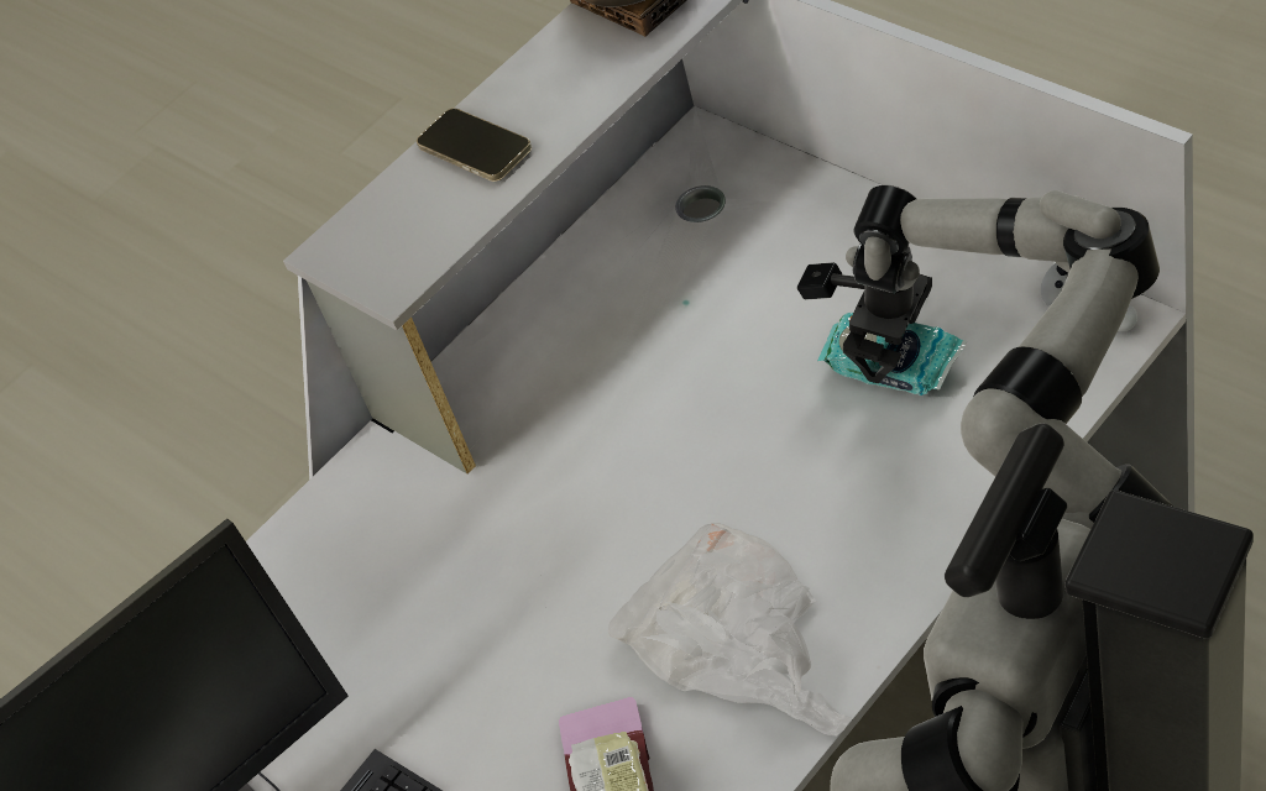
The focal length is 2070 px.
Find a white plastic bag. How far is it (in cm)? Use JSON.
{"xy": [716, 582], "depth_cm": 237.6}
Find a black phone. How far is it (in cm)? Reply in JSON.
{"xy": [474, 145], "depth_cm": 251.7}
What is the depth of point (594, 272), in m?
2.779
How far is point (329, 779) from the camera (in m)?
2.351
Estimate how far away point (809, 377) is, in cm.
258.3
